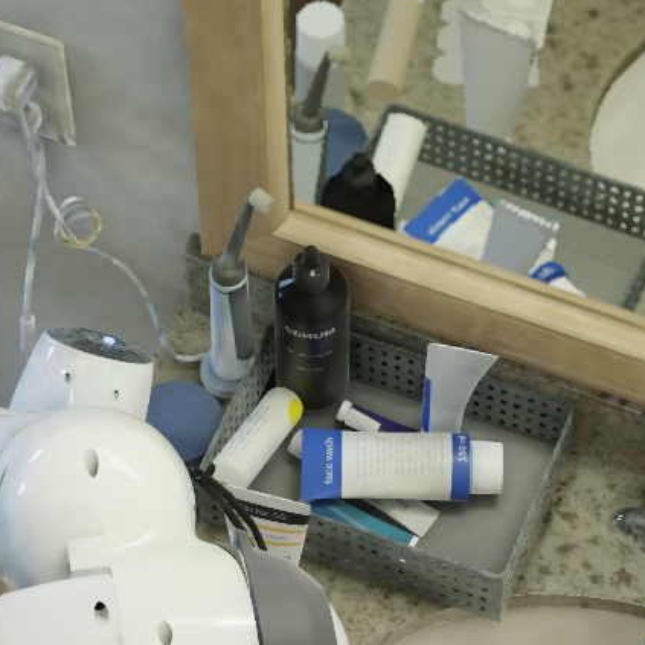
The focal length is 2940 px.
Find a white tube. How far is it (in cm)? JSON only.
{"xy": [372, 464], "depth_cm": 206.4}
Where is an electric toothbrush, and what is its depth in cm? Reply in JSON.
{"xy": [240, 348], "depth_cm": 209.1}
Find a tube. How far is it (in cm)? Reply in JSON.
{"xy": [442, 374], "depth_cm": 203.1}
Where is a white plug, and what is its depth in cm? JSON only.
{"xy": [12, 75], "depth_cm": 202.9}
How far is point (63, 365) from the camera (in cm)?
181.2
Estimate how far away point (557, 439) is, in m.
2.106
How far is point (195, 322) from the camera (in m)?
2.187
